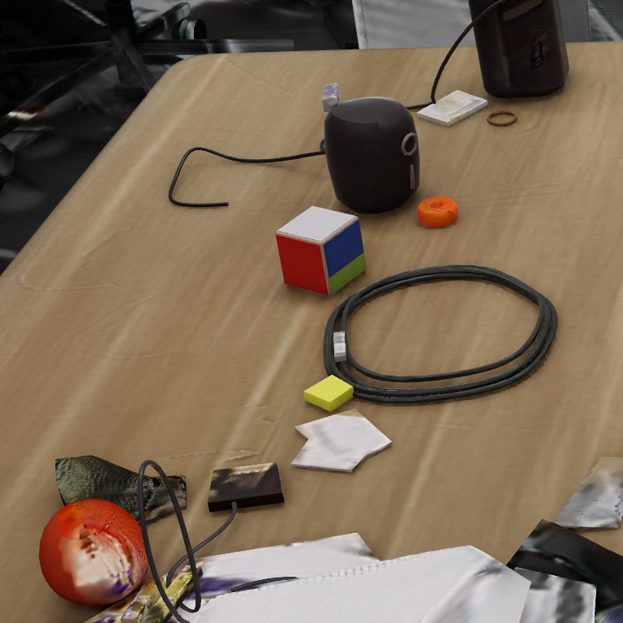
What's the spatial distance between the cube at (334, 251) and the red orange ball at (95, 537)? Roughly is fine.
0.5 m.
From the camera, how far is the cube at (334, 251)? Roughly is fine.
1.8 m.
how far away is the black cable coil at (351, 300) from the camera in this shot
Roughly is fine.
1.8 m.
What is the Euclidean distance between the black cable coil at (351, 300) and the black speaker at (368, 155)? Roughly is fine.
0.2 m.
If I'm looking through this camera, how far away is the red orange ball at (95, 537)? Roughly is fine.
1.4 m.
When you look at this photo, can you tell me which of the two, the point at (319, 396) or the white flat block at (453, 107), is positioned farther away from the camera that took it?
The white flat block at (453, 107).
